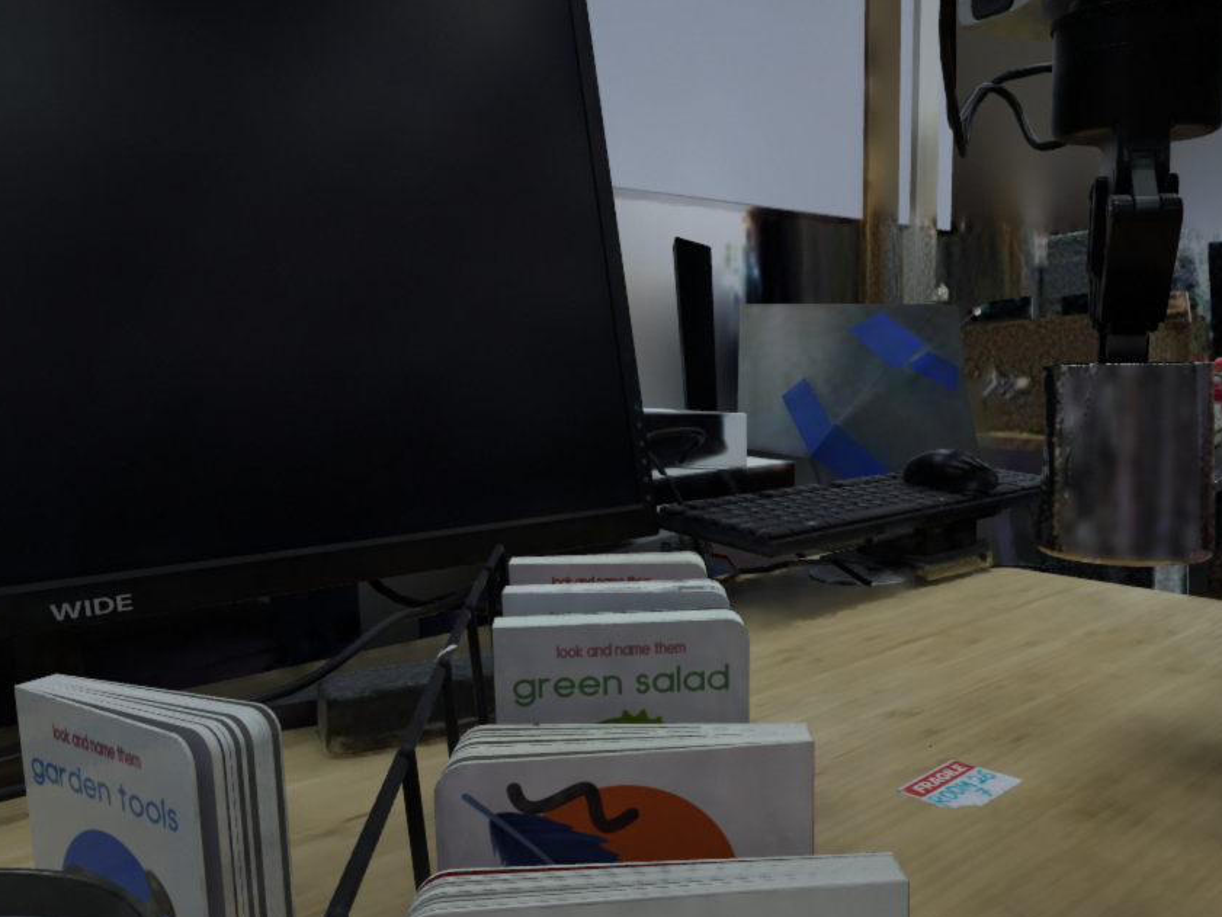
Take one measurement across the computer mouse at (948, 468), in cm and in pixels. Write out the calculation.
Real size ≈ 8.4 cm
Opposite edges: (905, 466), (995, 472)
Size in the image = √((995 - 905)² + (472 - 466)²) = 90 px
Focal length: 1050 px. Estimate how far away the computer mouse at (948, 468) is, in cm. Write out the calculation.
Depth = focal length × real size / size in the image = 1050 × 8.4 / 90 = 98.0 cm
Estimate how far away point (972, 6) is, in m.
0.51
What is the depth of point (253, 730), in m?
0.28
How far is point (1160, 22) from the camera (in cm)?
43.0
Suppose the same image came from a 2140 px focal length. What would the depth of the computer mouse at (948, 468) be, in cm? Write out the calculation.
Depth = focal length × real size / size in the image = 2140 × 8.4 / 90 = 199.7 cm
